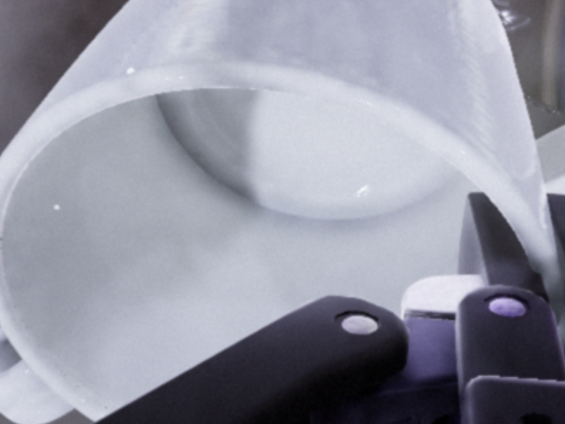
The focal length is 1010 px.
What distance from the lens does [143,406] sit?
101mm

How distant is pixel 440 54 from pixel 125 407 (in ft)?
0.22

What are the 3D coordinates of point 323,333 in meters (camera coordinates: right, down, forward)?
(0.005, 0.014, 0.114)

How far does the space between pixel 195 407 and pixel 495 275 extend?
0.05m

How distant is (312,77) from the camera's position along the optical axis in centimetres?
12.3

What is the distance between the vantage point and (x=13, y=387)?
181 millimetres

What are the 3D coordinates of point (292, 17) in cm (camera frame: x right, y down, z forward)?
(0.1, -2.6, 13.4)

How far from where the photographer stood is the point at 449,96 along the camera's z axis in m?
0.13

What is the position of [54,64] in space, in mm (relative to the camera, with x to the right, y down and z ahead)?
(-82, -53, 368)

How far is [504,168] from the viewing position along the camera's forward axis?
0.426 feet

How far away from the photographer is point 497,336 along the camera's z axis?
0.11 m

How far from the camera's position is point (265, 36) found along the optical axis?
12.9 cm

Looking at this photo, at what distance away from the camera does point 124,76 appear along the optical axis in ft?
0.42

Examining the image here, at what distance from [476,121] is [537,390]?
4.5 cm

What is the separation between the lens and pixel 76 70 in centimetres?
14.2

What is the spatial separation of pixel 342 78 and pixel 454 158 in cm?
1.7
